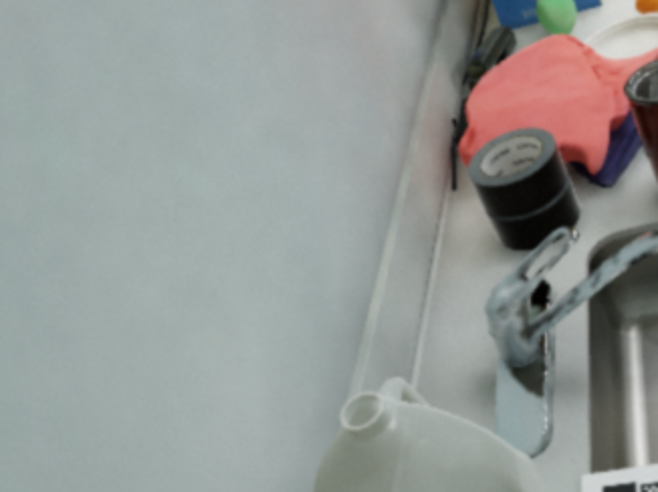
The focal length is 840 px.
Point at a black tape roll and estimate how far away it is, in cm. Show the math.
Location: (509, 166)
Endpoints: (476, 193), (558, 152)
Apparent size = sqrt((558 - 476)^2 + (193 - 152)^2) = 92 px
Physical size: about 10.9 cm
Distance from the camera = focal length * physical size / apparent size = 840 * 10.9 / 92 = 99.5 cm
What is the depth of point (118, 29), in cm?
61.7
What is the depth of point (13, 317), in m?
0.48
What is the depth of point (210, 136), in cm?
70.5
